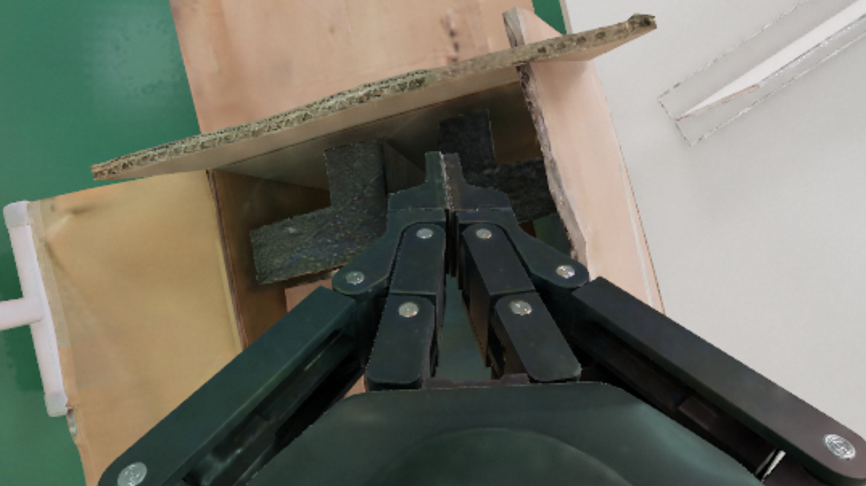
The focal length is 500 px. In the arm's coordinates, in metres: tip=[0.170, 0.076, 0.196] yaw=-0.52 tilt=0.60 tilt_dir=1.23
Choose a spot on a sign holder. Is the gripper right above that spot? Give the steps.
Sign holder: at (707, 90)
Where the gripper would land: (461, 199)
Gap right in the image ≈ 0.185 m
Gap up in the image ≈ 0.074 m
Image right, in the arm's axes = (cos(yaw), sin(yaw)) = (cos(-0.52), sin(-0.52)) = (0.868, -0.497)
Image up, in the arm's axes = (-sin(yaw), cos(yaw)) = (0.497, 0.868)
Move = gap right × image right + gap up × image up = 0.185 × (0.868, -0.497) + 0.074 × (0.497, 0.868) = (0.197, -0.028) m
Goal = tip + move = (0.170, 0.076) + (0.197, -0.028) = (0.367, 0.048) m
Length of the move = √(0.197² + (-0.028)²) = 0.199 m
Lined up (within 0.02 m)? 0.199 ≥ 0.02, so no
